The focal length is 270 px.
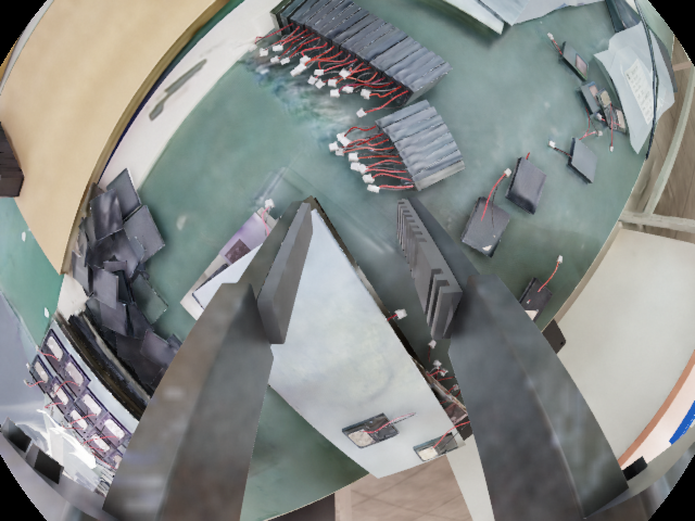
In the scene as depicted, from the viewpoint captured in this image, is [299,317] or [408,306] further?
[408,306]

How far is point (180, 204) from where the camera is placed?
14.9cm

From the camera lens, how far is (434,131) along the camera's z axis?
0.404 ft

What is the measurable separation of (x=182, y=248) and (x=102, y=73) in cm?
16.1

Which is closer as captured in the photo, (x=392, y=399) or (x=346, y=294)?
(x=346, y=294)

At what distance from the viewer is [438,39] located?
13.3 centimetres

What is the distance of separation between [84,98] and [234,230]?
0.18 metres

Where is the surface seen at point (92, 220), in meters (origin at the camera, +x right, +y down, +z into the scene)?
(-0.179, -0.028, 0.132)

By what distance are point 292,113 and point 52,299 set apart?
0.952ft

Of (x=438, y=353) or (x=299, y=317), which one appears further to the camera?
(x=438, y=353)

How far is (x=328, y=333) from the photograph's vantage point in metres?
0.13

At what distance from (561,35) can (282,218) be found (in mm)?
282

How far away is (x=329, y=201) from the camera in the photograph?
15.4 centimetres

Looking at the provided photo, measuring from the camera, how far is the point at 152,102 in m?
0.13

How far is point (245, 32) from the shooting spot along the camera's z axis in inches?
4.98

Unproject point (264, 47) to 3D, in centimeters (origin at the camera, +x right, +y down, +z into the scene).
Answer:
(-5.2, -13.4, 13.0)

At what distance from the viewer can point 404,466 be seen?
17.4 cm
